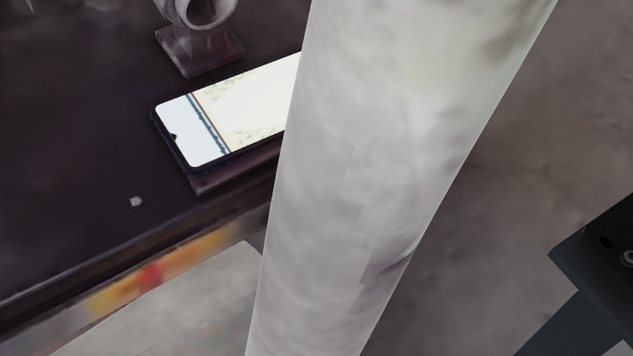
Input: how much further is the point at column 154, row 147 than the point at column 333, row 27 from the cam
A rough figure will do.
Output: 25 centimeters
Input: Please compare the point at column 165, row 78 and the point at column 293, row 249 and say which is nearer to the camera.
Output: the point at column 293, row 249
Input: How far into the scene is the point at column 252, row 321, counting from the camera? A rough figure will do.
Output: 70 centimeters
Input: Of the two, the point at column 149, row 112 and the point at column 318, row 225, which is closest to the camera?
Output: the point at column 318, row 225
